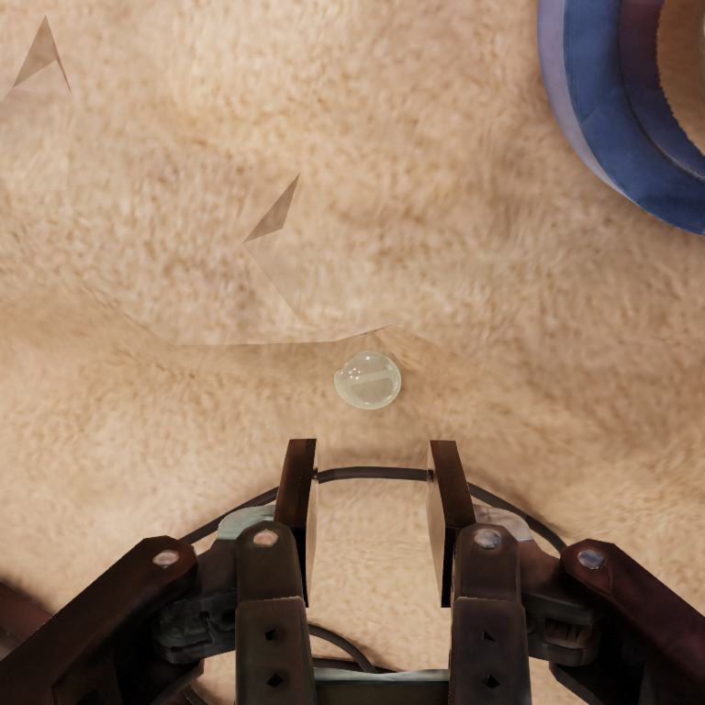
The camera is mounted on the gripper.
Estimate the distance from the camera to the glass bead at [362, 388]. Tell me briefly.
It's roughly 0.22 m from the lens.
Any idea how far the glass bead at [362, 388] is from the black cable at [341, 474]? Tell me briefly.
approx 0.03 m
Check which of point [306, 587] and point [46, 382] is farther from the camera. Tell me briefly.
I think point [46, 382].
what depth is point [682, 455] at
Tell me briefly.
Maybe 0.22 m.
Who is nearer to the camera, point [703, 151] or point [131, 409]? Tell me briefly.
Point [703, 151] is closest.
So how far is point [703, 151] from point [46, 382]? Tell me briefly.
~0.19 m
